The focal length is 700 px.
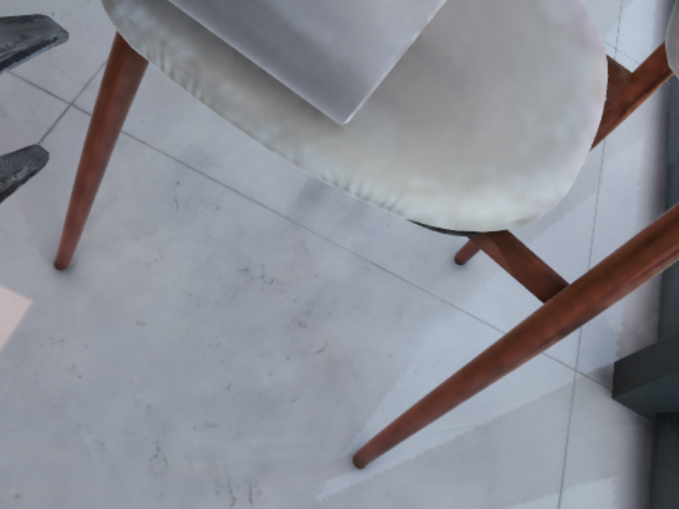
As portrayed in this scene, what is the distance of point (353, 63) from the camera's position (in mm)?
355

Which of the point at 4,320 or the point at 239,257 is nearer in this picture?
the point at 4,320

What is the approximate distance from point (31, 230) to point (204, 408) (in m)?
0.287

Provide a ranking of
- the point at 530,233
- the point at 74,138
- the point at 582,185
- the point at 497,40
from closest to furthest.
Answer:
the point at 497,40 < the point at 74,138 < the point at 530,233 < the point at 582,185

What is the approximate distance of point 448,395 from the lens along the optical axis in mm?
649

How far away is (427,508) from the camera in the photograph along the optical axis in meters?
0.838

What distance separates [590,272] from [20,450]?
0.568 meters

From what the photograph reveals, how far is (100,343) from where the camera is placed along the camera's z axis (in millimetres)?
778

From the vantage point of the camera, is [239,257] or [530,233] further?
[530,233]

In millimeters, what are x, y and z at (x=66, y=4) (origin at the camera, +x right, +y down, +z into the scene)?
(-383, -351, 976)

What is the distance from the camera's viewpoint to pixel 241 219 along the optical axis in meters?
0.924

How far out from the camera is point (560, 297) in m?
0.516

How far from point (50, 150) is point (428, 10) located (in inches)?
26.22

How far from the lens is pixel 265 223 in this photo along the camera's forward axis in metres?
0.936

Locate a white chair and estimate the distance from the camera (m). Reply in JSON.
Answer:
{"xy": [488, 70], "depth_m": 0.543}

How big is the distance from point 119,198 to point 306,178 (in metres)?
0.265

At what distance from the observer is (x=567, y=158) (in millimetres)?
551

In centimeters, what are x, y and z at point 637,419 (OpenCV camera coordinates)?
(43.9, 24.4, 103.3)
